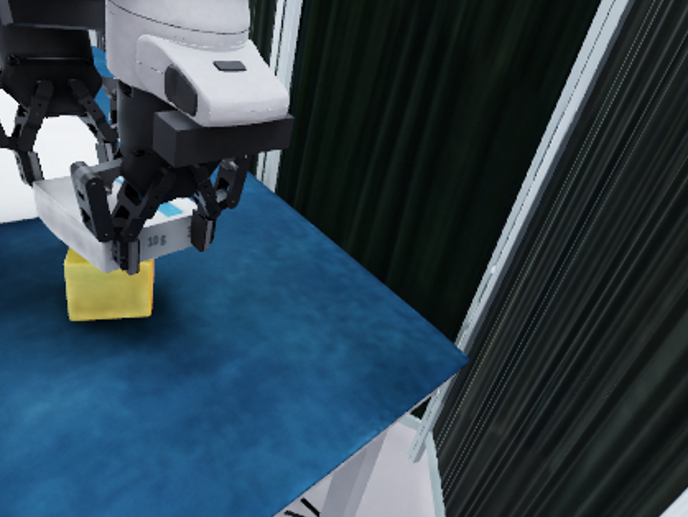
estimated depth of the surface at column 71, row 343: 0.49 m
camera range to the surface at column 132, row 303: 0.51 m
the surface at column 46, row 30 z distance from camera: 0.44 m
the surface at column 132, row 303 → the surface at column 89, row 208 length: 0.18 m
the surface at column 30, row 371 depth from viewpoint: 0.46 m
